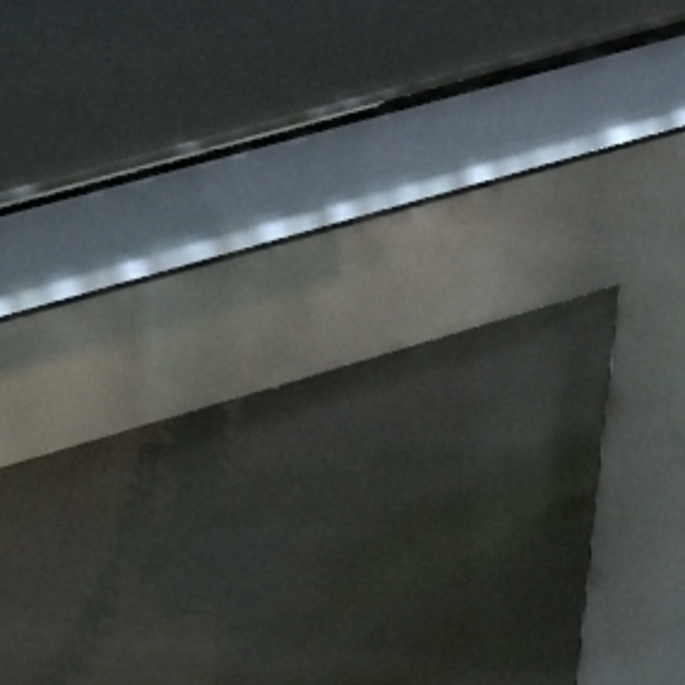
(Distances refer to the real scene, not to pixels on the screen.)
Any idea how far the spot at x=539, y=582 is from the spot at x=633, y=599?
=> Roughly 3.1 centimeters.
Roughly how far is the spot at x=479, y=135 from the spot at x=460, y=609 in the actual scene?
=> Just about 12.5 centimeters.
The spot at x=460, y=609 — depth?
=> I'd estimate 82.9 centimeters.
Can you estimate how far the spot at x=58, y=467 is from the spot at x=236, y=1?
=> I get 12.2 centimeters.
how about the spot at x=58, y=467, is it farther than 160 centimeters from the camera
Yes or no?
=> No
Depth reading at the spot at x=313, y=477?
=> Looks like 78.1 centimeters.
